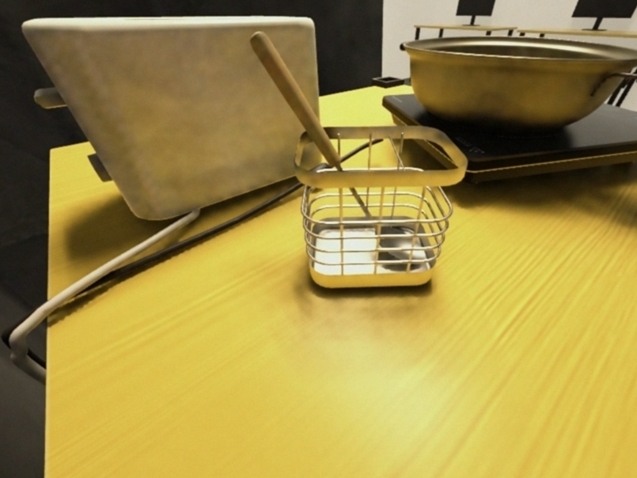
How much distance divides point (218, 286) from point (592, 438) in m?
0.24

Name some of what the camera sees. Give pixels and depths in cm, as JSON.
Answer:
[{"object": "wooden-handled utensil", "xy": [275, 70], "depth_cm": 17.1}, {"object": "silver wire utensil holder", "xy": [341, 252], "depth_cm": 17.7}, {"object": "metal pot", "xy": [575, 69], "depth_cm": 21.3}, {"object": "black cord", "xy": [159, 256], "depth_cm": 24.3}]

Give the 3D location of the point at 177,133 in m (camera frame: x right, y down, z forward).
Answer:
(-0.116, -0.090, 0.243)

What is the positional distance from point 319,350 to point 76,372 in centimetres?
14.2

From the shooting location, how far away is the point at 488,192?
292 millimetres

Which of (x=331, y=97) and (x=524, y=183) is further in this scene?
(x=331, y=97)

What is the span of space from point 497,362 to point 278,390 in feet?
0.42

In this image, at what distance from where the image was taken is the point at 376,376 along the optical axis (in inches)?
6.17

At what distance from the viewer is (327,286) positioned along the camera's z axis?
204 mm

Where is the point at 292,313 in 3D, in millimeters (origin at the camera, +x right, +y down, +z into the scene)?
(-16, 52, 195)

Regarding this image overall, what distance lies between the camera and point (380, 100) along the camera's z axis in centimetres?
61.2

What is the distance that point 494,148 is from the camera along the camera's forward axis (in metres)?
0.27

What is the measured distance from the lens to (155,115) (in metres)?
0.23

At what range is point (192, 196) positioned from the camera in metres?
0.28

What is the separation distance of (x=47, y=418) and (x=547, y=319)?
0.982ft

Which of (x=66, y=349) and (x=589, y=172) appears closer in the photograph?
(x=66, y=349)

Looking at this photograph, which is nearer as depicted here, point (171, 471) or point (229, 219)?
point (171, 471)

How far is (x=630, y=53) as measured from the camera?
0.27 metres
